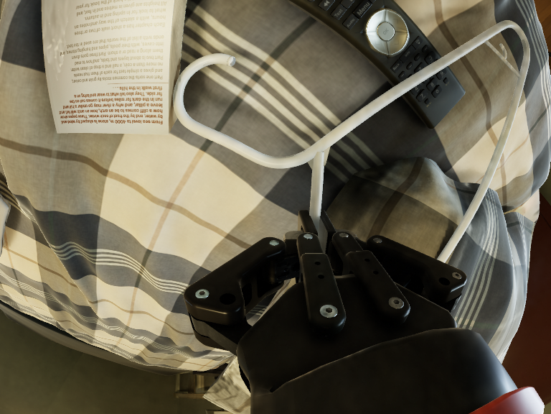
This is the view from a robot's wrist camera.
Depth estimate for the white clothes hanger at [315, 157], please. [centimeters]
Roughly 14.6 cm from the viewpoint.
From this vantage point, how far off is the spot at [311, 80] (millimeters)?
Maybe 166 mm.
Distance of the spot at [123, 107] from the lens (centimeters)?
Estimated at 13.4 cm.
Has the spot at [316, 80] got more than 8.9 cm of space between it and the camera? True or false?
true
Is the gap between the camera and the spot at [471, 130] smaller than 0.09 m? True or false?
false
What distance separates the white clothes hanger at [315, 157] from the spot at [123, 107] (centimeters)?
Best guess: 13.5 cm.
